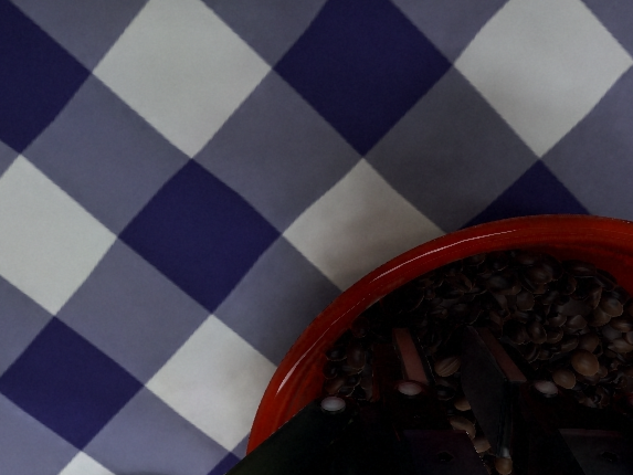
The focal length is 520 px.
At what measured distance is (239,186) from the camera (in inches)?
7.18

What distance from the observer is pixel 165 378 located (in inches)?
7.92

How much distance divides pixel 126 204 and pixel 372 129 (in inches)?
3.55

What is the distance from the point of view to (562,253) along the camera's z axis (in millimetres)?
160

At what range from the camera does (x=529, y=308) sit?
170 millimetres

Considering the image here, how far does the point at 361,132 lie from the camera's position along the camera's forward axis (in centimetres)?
17.7

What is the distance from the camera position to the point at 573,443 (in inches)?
3.67

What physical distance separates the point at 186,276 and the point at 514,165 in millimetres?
123

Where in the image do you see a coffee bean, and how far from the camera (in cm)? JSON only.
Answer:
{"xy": [449, 362], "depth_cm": 16.7}

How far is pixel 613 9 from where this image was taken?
6.49 inches

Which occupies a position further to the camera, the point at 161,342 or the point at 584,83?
the point at 161,342

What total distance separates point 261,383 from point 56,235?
0.09 m

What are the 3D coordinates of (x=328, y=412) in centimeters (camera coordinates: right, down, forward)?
(0.3, 3.8, 11.2)

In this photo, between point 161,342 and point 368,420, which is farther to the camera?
point 161,342

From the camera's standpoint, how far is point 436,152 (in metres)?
0.18

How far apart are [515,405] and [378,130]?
0.10 meters

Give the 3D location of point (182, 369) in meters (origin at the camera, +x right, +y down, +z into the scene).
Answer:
(-0.051, 0.050, 0.200)

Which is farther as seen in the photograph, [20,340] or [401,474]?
[20,340]
